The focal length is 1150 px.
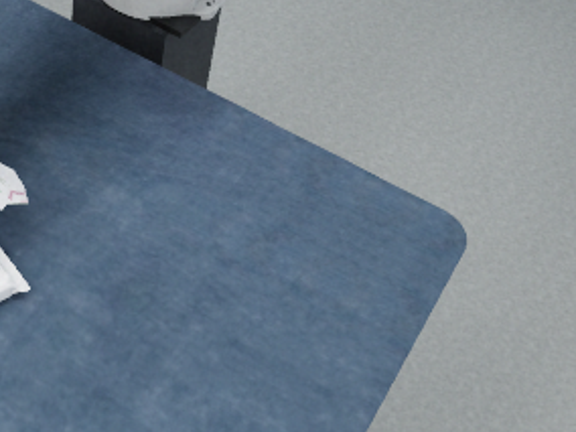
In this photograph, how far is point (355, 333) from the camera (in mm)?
1139

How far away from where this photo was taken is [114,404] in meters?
1.03

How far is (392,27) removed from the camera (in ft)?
9.08

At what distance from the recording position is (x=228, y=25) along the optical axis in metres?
2.66

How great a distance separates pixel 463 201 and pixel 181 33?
1138 millimetres

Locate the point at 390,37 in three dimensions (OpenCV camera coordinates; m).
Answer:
(0.241, -0.422, 2.738)

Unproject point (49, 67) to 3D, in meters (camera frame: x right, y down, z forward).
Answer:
(-0.276, -0.172, 1.317)

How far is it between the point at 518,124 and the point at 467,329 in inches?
24.54

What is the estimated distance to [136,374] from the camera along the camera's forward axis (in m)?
1.06

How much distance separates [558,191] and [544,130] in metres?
0.19

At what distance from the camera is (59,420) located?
1.01 meters

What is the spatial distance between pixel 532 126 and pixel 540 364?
25.99 inches

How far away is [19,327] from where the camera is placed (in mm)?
1067

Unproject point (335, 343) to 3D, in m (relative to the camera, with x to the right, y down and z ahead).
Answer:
(0.045, 0.123, 1.126)

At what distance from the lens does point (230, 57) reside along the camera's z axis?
8.467 ft

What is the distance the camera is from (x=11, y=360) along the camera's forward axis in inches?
40.99
